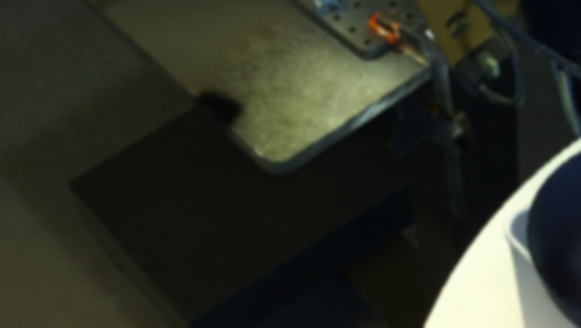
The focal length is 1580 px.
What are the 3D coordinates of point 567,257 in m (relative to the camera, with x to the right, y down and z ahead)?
(0.200, 0.067, 1.146)

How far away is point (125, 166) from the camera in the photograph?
7.778ft

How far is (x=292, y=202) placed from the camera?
2.265m

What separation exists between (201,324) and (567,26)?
120.2 cm

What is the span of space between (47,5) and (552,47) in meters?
2.032

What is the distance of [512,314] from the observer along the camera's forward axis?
1.405m

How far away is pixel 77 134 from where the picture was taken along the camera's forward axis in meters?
2.728

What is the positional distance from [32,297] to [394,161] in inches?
24.78

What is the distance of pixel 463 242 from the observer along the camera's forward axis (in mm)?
1870

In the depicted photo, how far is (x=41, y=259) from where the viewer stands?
100.13 inches

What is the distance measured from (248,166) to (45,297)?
1.363 feet

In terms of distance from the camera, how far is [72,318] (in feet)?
8.033

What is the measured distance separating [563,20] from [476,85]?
3.91 inches

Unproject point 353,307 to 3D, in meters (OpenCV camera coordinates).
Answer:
(0.095, 0.216, 2.378)

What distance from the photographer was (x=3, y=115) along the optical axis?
2.790 metres

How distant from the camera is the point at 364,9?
157.3 centimetres

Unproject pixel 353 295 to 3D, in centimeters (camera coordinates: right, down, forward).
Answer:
(9.6, 19.8, 239.4)
